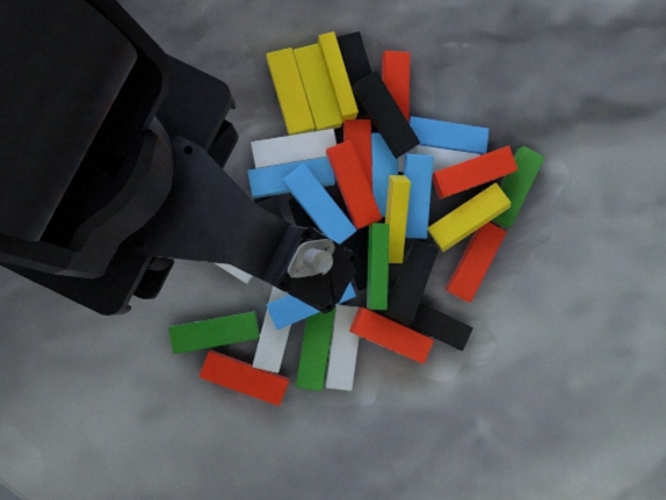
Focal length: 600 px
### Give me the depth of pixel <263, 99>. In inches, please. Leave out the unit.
15.0

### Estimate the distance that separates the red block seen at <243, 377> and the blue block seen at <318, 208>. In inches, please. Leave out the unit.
4.4

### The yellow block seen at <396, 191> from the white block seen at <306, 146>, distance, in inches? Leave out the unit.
2.5

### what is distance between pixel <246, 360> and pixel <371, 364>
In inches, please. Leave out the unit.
3.1

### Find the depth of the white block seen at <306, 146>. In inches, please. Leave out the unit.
14.6

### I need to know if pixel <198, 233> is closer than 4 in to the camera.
No

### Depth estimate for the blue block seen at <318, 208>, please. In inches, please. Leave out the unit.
14.1

